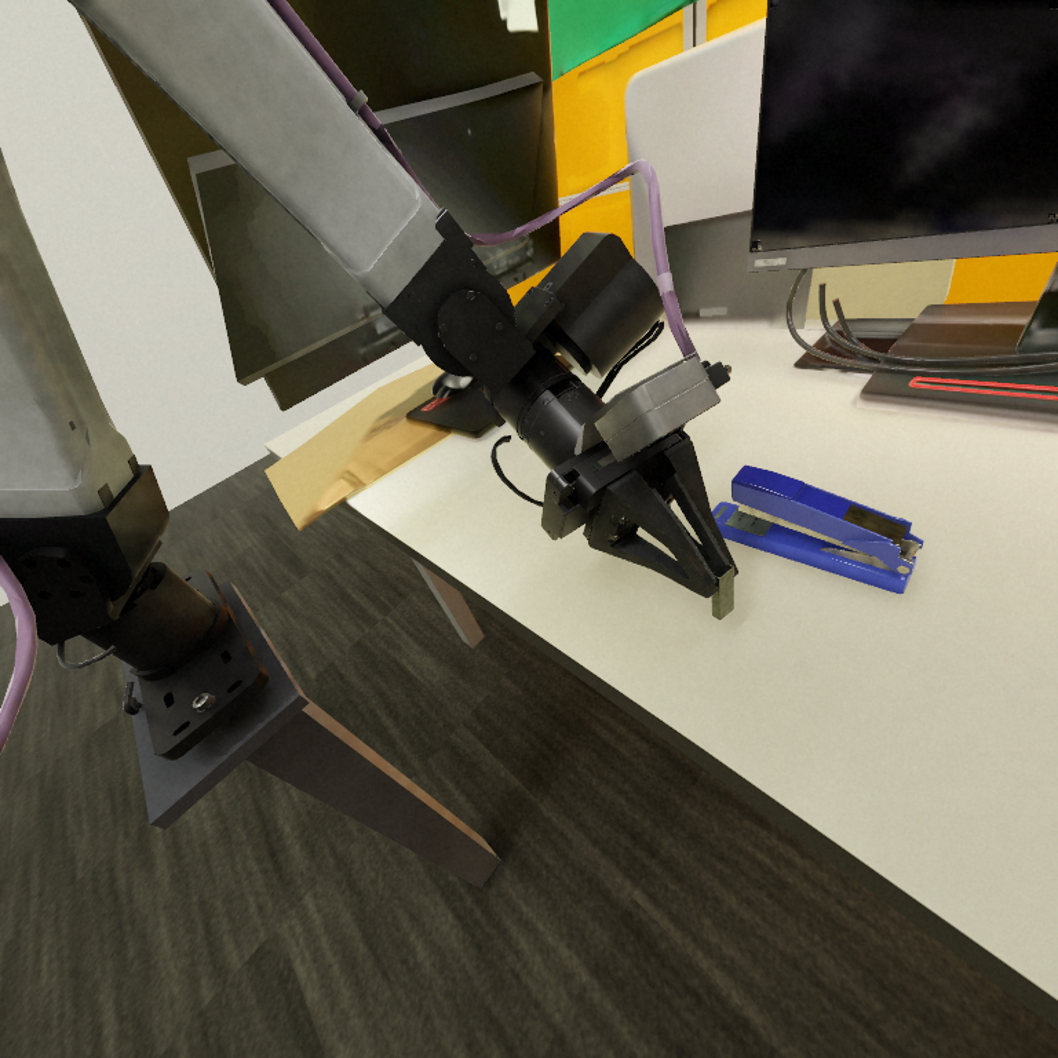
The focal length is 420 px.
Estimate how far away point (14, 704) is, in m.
0.176
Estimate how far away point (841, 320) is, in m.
0.459
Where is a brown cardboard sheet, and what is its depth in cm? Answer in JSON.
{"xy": [306, 495], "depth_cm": 54.9}
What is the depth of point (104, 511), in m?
0.237
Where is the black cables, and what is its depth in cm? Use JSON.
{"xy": [967, 372], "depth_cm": 36.3}
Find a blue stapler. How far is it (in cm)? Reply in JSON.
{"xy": [780, 518], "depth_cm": 28.7}
